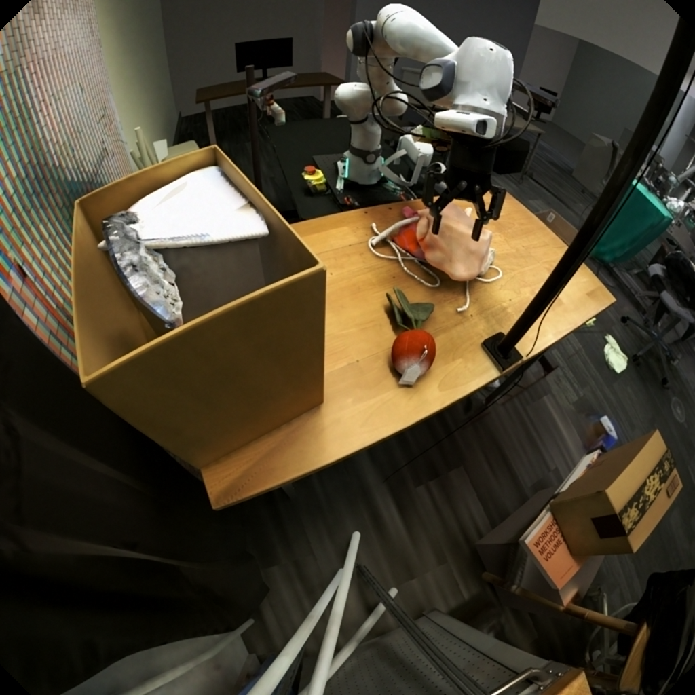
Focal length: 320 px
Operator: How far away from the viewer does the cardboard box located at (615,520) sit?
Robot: 50.9 centimeters
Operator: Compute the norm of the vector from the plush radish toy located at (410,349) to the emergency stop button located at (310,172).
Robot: 88.5 centimeters
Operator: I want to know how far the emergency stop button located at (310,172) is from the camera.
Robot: 108.4 centimeters
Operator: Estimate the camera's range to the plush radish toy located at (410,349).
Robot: 54.3 centimeters
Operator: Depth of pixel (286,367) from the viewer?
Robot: 38.6 centimeters
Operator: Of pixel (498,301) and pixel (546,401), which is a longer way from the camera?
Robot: pixel (546,401)
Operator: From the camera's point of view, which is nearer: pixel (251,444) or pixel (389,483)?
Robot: pixel (251,444)
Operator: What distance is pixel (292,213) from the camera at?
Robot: 210.6 centimeters
